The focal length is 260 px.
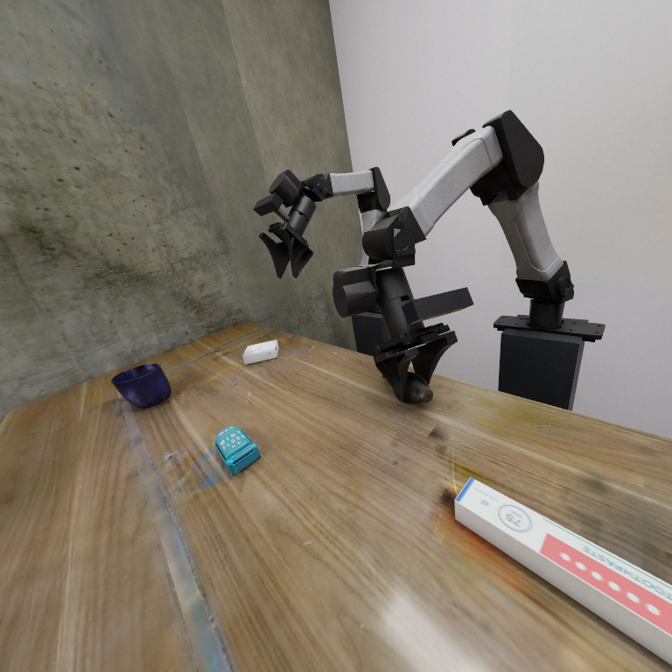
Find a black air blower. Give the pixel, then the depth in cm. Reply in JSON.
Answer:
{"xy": [413, 388], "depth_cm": 41.5}

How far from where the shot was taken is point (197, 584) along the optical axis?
0.261 meters

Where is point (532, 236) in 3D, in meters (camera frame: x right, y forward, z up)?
(0.366, 0.487, 0.185)

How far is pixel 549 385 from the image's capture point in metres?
0.596

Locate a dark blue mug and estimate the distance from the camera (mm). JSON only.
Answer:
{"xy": [142, 384], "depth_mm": 579}

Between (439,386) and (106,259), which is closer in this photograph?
(439,386)

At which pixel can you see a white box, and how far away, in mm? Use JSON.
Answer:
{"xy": [252, 354], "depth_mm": 713}

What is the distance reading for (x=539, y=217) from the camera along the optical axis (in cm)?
48.0

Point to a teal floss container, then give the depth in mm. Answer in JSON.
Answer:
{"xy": [237, 440], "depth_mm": 397}

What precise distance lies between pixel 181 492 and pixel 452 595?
1.144 feet

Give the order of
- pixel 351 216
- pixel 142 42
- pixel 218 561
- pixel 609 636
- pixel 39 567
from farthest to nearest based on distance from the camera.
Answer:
pixel 351 216 → pixel 142 42 → pixel 39 567 → pixel 218 561 → pixel 609 636

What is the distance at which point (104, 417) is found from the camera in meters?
0.603

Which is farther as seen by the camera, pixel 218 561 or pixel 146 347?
pixel 146 347

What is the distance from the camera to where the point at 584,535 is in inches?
9.41

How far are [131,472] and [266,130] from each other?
129.1cm

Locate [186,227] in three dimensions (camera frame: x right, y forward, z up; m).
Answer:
(-0.553, 0.969, 0.401)

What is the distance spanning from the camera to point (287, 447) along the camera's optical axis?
41.0cm

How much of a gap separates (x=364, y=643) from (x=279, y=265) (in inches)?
27.50

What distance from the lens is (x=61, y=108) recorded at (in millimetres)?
729

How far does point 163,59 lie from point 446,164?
3.551ft

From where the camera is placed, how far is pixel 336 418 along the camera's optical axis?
451 mm

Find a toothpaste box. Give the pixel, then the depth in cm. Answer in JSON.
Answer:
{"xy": [567, 562], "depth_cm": 20.3}
